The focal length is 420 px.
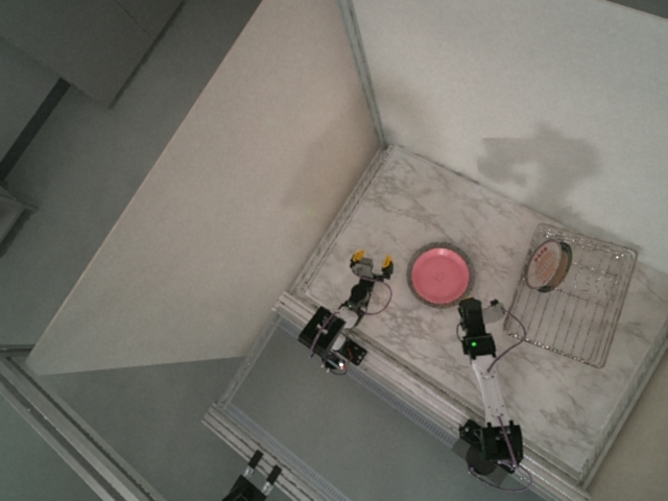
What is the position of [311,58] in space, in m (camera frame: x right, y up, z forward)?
(-0.056, 0.477, 1.039)

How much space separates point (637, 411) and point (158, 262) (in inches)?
59.45

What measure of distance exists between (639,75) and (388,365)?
1135mm

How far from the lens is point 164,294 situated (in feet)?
3.353

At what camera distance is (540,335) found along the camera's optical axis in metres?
1.432

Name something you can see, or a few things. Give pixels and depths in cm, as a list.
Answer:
- pink plate (448, 272): 150.8 cm
- large grey speckled plate (469, 262): 150.3 cm
- small white plate (544, 263): 139.8 cm

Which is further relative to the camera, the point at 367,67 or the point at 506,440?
the point at 367,67

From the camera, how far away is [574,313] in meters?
1.421

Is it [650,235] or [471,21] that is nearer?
[471,21]

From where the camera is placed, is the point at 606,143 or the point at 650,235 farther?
the point at 650,235

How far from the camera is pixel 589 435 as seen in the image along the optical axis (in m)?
1.341

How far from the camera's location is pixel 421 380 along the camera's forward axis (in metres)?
1.503

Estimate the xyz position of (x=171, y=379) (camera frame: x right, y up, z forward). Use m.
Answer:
(-0.987, -0.784, 2.537)

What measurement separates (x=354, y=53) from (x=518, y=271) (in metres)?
0.926

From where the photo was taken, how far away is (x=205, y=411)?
2447mm

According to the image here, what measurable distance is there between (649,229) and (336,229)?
1034 millimetres

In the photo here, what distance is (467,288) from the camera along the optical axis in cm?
148.9

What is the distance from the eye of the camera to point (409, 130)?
4.949 feet
